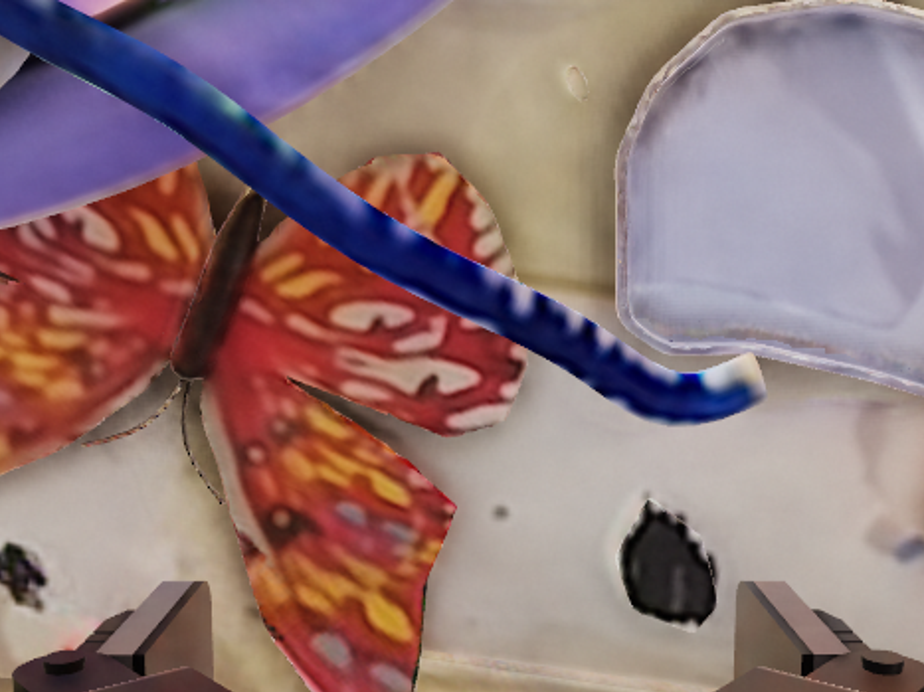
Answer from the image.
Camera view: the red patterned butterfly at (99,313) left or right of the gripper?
Left
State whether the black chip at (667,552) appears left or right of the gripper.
Right
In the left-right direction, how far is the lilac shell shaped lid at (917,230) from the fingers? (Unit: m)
Right 0.095 metres
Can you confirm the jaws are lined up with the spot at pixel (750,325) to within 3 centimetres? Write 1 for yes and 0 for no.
0
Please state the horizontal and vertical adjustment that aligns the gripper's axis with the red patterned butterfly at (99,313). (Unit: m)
Left 0.085 metres and up 0.049 metres
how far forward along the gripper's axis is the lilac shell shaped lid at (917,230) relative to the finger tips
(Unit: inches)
2.5 inches
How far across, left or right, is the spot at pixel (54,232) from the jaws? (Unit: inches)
Left 3.7 inches
